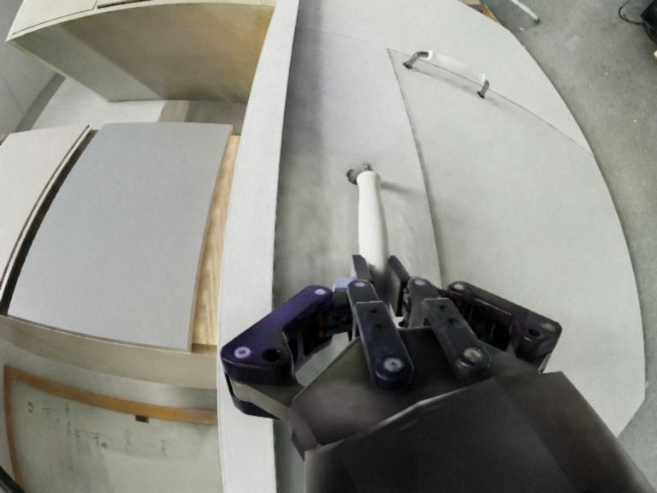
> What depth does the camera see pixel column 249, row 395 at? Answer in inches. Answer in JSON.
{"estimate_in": 3.2}
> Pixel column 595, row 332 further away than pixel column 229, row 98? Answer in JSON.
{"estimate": false}
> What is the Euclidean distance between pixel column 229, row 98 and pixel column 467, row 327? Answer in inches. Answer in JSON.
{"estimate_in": 47.3}
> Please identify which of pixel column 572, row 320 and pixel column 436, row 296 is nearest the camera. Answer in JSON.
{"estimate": "pixel column 436, row 296"}
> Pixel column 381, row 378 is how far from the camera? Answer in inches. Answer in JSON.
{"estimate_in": 2.7}
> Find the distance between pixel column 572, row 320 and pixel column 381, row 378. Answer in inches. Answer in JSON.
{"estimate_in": 13.4}
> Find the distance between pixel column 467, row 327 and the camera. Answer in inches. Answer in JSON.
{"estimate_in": 3.4}
